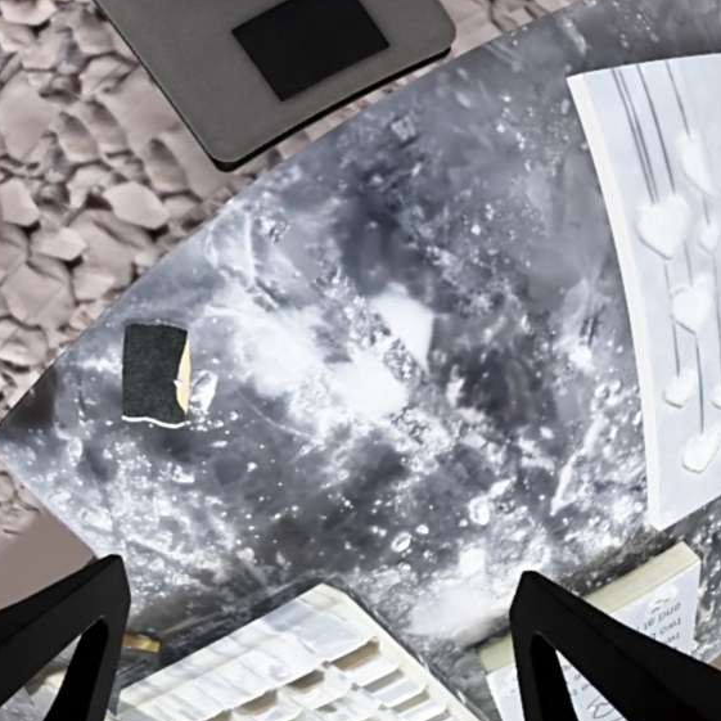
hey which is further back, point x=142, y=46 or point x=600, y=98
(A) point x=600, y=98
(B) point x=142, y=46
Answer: (B) point x=142, y=46
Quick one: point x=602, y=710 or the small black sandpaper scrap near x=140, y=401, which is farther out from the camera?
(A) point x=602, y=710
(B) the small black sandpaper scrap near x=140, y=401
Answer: (A) point x=602, y=710
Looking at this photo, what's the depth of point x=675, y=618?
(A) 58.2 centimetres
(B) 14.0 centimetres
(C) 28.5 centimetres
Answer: (C) 28.5 centimetres
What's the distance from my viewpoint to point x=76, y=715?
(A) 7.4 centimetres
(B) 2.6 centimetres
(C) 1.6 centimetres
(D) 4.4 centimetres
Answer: (A) 7.4 centimetres
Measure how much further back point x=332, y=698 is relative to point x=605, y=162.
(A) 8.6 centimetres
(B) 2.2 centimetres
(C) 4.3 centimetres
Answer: (C) 4.3 centimetres
